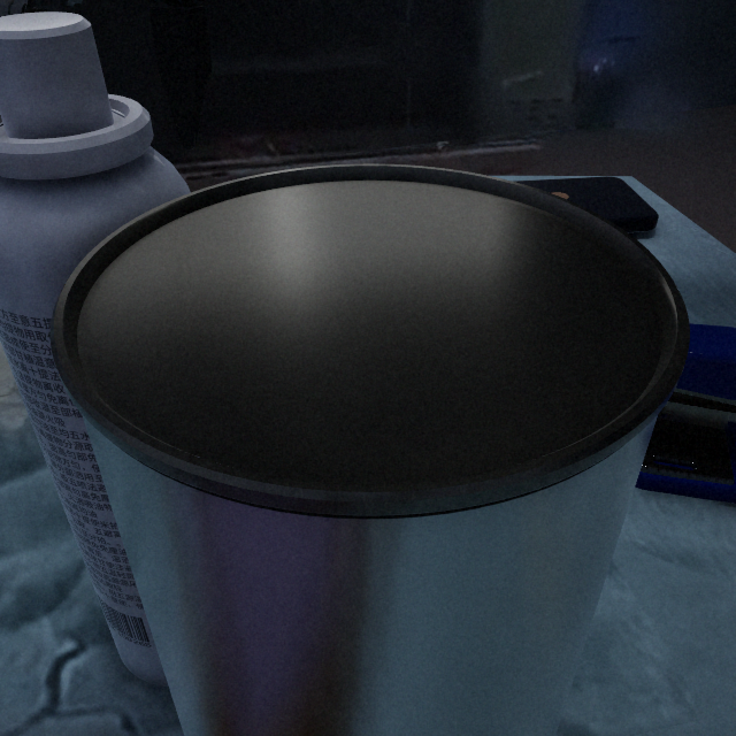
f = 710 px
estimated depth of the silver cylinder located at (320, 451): 73 millimeters
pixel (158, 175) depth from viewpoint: 134 millimeters
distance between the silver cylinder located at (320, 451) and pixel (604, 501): 34 millimeters
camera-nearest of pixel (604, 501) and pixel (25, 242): Pixel (604, 501)
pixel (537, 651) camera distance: 93 millimeters
